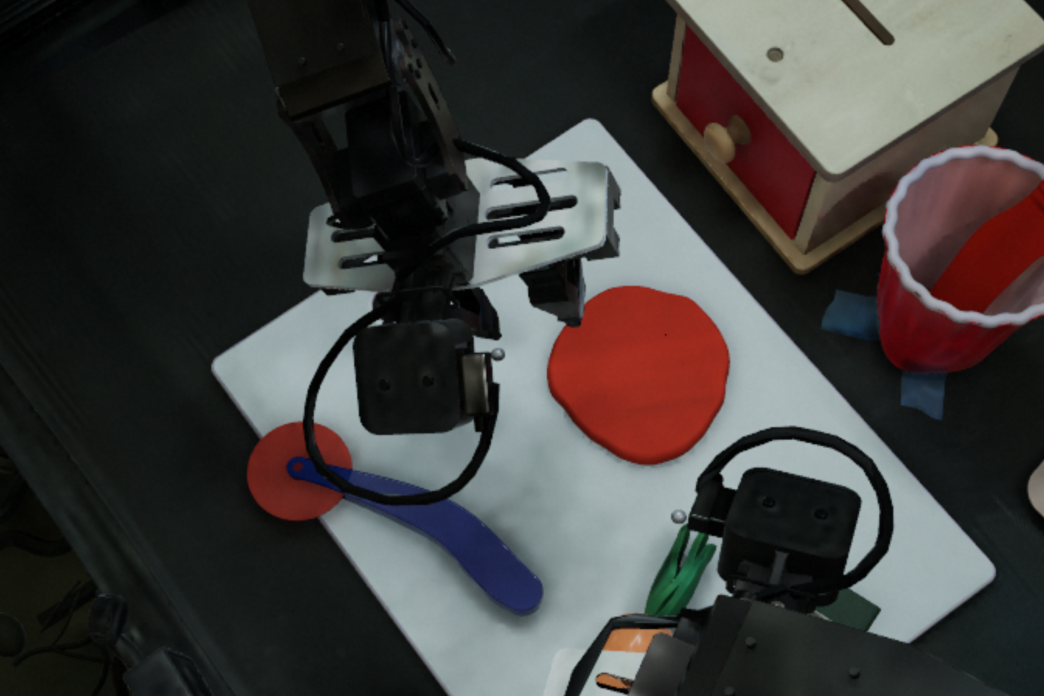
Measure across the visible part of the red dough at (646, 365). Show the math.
Real size ≈ 9.9 cm
Endpoints: (581, 431), (702, 310)
Size in the image = √((702 - 581)² + (431 - 310)²) = 171 px
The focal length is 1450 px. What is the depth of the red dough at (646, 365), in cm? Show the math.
Distance = focal length × real size / size in the image = 1450 × 9.9 / 171 = 83.9 cm
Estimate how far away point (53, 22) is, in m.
0.924
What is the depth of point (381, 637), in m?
0.787
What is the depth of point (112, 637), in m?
0.763
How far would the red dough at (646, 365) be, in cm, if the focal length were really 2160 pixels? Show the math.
Distance = focal length × real size / size in the image = 2160 × 9.9 / 171 = 125.1 cm
